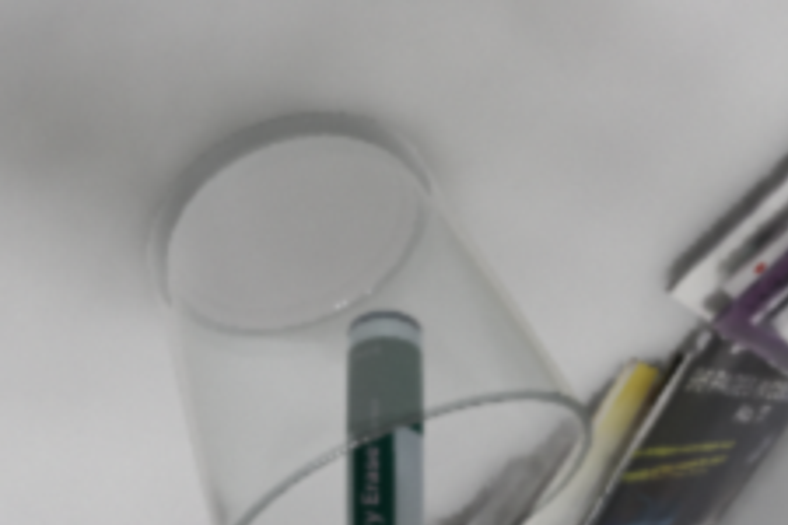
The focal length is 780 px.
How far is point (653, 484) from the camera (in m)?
0.39
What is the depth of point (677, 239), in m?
0.28
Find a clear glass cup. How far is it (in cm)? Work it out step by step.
Pixel: (257, 250)
Opposite edges: (192, 450), (484, 259)
Size in the image = sqrt((484 - 192)^2 + (450 - 259)^2) = 349 px
Physical size ≈ 7.0 cm
Depth = focal length * physical size / size in the image = 780 * 7.0 / 349 = 15.6 cm
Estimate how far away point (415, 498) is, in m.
0.17
